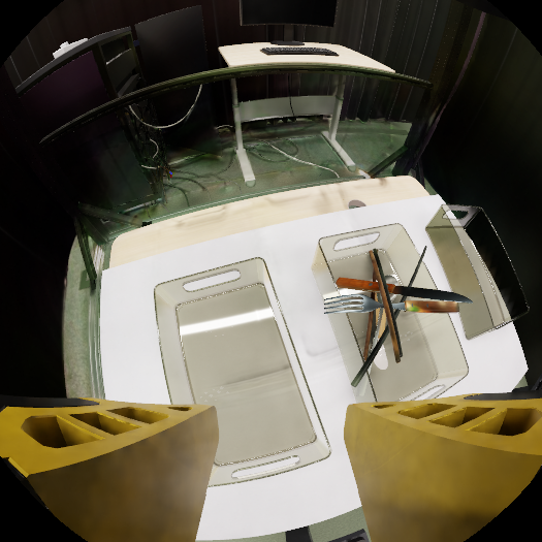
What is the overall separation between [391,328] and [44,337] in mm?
1427

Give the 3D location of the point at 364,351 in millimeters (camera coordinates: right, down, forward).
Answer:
(135, 118, 304)

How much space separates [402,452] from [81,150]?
52.99 inches

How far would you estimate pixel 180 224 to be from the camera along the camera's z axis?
449mm

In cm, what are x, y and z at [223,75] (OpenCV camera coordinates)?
(-17.4, -68.8, 60.6)

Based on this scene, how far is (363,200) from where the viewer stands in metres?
0.480

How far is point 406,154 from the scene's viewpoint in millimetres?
1156

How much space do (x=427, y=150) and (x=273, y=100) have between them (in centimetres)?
112.3

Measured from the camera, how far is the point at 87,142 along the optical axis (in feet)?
2.424

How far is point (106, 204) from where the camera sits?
113.8 cm

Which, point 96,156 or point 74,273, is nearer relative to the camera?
point 96,156

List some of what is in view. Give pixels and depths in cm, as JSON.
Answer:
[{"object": "knife", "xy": [394, 290], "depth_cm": 27.8}, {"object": "smoky clear plastic bin", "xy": [491, 291], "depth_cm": 34.3}, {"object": "fork", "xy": [429, 309], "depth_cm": 24.8}, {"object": "brown wooden chopstick", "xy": [389, 320], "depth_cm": 22.0}]

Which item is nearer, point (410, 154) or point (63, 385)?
point (63, 385)

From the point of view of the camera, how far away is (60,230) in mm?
1065

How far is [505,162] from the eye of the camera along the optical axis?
704 mm

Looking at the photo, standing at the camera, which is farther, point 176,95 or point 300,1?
point 176,95

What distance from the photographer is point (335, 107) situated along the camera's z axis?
126.8 centimetres

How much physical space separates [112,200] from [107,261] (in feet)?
1.205
